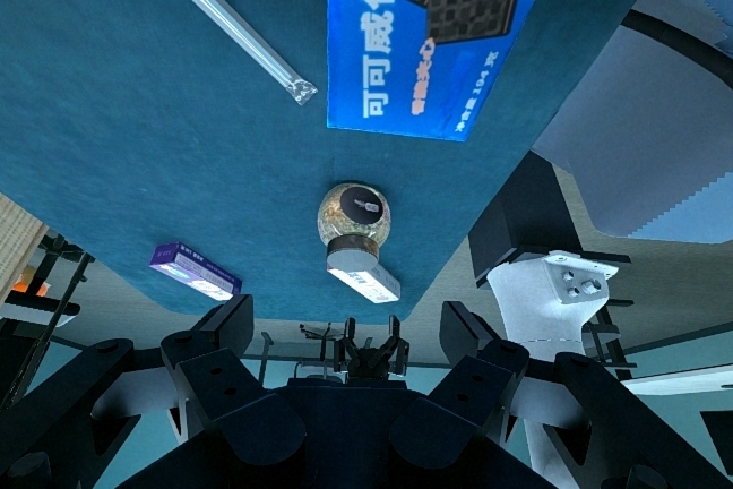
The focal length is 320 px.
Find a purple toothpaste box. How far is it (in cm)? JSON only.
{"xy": [197, 272], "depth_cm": 60.0}
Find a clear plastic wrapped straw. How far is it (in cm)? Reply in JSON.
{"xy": [249, 43], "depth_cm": 25.7}
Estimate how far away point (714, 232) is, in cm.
43.9
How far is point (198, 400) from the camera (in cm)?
6.5
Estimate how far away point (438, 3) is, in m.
0.148
